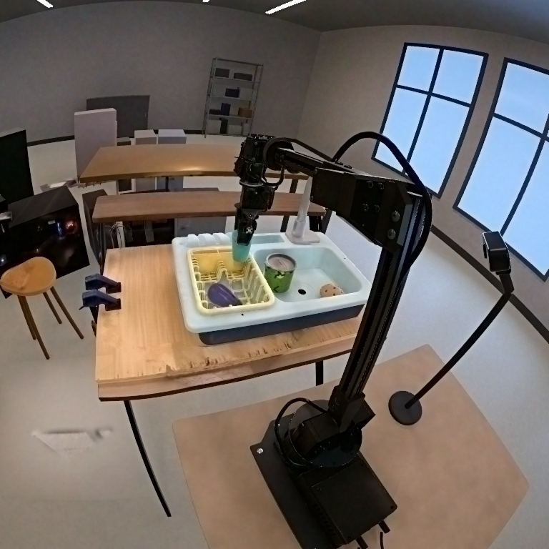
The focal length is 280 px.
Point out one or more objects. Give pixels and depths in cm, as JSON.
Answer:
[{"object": "stool", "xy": [35, 282], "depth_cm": 83.3}, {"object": "yellow dish rack", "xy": [224, 262], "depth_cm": 56.1}, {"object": "grey faucet", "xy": [298, 234], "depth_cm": 65.4}]

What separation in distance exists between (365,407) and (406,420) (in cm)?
20.5

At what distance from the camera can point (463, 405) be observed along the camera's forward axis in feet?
1.521

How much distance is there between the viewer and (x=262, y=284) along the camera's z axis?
498 millimetres

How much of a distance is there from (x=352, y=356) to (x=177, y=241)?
1.472 ft

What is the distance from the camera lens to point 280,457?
0.344 m

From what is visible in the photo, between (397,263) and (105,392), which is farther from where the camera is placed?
(105,392)

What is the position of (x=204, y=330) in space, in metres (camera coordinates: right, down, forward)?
(-0.106, 0.085, 0.405)

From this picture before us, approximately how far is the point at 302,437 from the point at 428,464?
0.291m

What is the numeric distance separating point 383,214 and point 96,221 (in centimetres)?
63.4

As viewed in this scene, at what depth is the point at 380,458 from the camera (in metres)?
0.366

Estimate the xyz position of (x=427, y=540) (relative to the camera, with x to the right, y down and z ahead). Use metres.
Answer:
(0.240, 0.416, 0.239)

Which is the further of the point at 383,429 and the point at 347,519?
the point at 383,429

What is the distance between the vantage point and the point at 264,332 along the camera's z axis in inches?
19.45

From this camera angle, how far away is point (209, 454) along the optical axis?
0.336 metres

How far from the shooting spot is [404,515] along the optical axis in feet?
0.922

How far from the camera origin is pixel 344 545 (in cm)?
24.5

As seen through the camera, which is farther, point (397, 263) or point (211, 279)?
point (211, 279)
